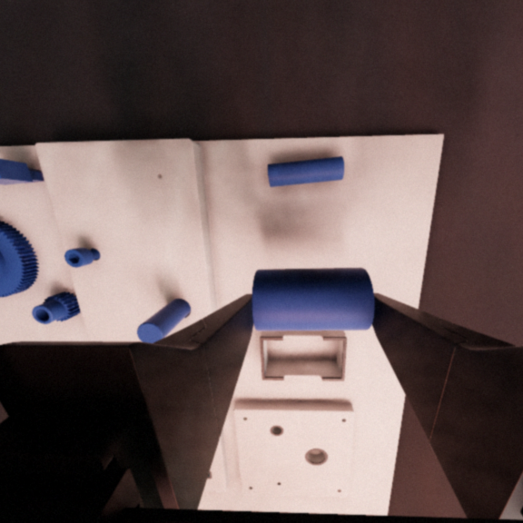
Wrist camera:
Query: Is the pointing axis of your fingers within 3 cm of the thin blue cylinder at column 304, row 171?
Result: no
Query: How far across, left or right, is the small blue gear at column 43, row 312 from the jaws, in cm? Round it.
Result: Something like 20 cm left.
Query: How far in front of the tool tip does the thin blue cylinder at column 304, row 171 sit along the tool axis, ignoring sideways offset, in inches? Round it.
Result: 2 in along the approach axis.
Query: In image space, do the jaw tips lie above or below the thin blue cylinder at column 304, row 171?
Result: The jaw tips appear below the thin blue cylinder at column 304, row 171 in the shot.
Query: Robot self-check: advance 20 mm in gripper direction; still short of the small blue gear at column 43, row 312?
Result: yes
